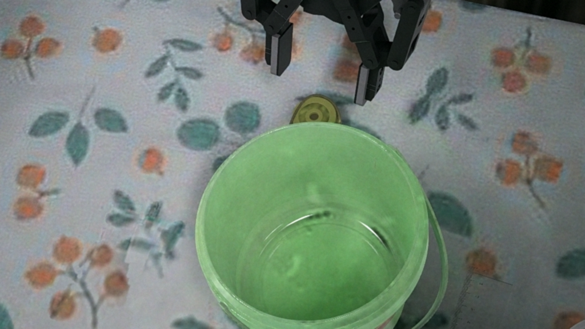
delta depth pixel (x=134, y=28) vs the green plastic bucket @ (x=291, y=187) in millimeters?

130

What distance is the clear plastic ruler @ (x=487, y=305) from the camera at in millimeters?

687

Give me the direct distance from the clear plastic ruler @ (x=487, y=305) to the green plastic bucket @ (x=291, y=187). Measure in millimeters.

162

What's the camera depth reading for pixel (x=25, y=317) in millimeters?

722

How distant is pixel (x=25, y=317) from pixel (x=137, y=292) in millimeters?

85

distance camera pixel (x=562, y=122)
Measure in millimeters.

748

